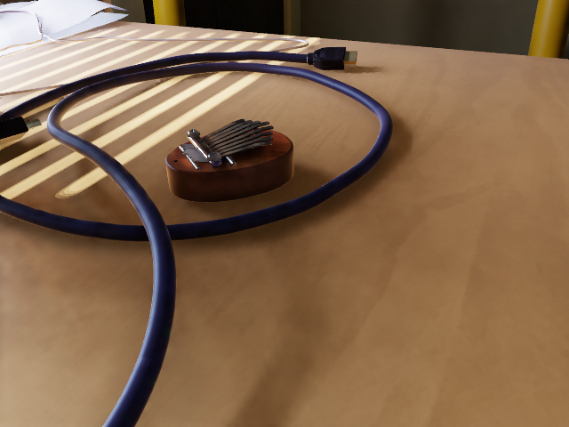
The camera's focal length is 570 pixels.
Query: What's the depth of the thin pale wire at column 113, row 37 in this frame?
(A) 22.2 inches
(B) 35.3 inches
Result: A
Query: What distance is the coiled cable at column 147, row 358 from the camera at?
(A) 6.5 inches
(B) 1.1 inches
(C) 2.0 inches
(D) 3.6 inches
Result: A
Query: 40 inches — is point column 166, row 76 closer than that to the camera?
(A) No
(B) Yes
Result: B
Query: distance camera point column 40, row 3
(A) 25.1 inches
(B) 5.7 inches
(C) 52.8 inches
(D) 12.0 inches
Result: A
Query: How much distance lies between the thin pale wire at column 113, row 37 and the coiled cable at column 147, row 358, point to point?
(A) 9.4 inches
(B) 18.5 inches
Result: B
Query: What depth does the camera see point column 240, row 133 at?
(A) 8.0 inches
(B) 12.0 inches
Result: B
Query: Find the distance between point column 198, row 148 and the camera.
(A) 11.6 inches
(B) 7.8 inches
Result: A
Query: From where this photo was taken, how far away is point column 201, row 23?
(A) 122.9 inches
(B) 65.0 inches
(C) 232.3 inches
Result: B
